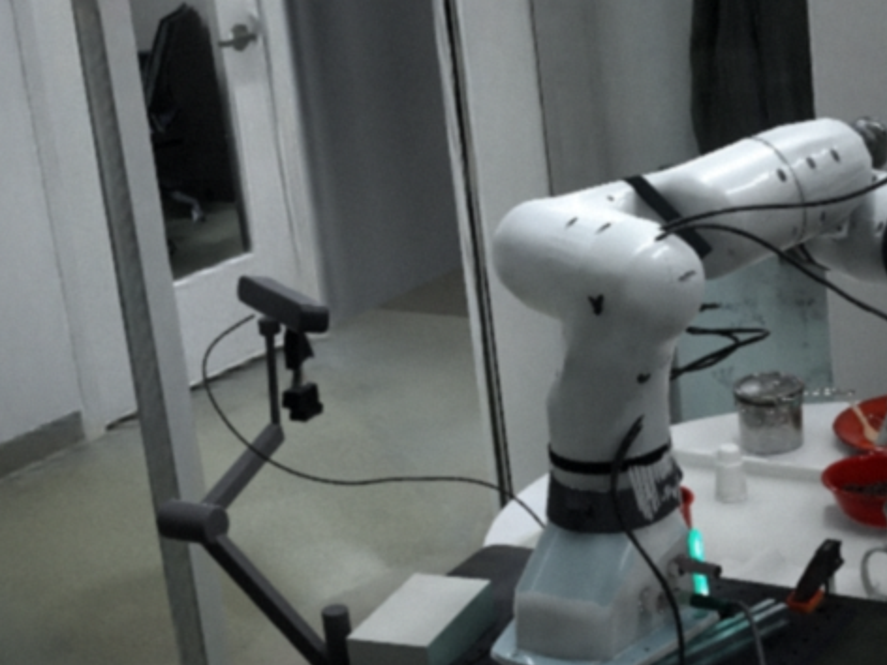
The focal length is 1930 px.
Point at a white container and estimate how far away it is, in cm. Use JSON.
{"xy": [728, 459], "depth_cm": 251.6}
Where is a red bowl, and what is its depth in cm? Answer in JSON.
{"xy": [857, 508], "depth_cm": 237.1}
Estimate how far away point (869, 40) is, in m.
3.28
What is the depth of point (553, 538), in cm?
175.2
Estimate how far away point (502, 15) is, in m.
3.72
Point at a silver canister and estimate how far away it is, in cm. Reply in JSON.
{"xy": [784, 423], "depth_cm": 267.1}
